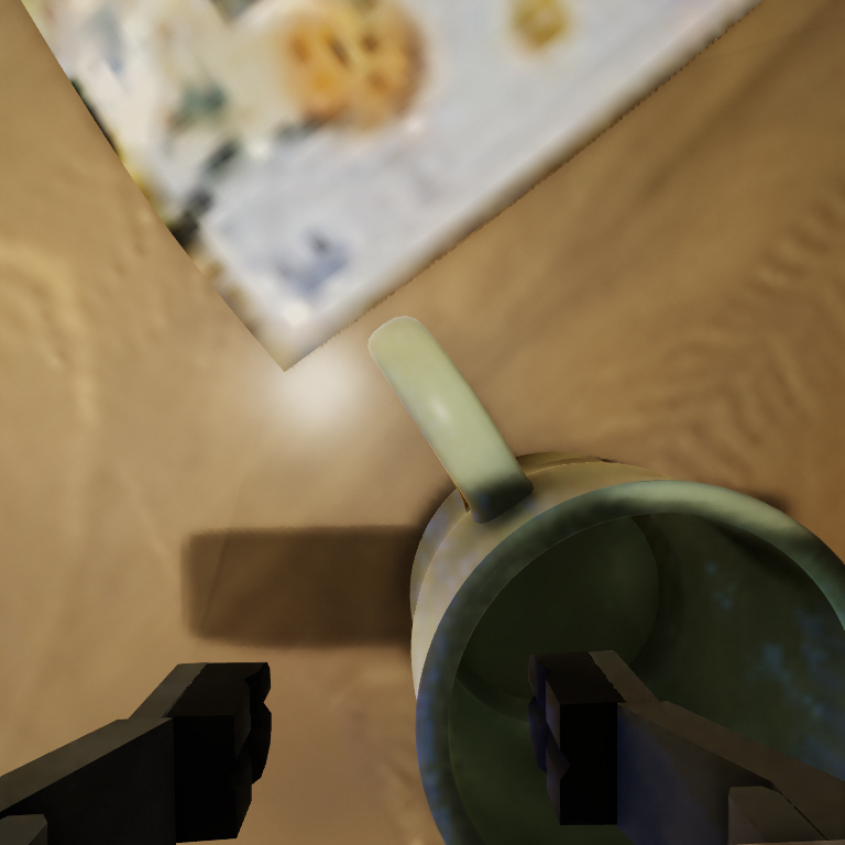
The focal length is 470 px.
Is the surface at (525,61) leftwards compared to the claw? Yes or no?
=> no
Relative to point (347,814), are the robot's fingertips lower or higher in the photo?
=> higher
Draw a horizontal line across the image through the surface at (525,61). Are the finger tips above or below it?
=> below
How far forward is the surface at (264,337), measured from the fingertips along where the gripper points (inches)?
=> 3.4 in
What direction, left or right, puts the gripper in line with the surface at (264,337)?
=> left
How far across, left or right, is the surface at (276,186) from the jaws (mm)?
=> 44 mm to the left
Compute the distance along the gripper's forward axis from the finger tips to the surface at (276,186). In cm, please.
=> 8.5 cm
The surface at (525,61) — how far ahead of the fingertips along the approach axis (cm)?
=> 8.5 cm
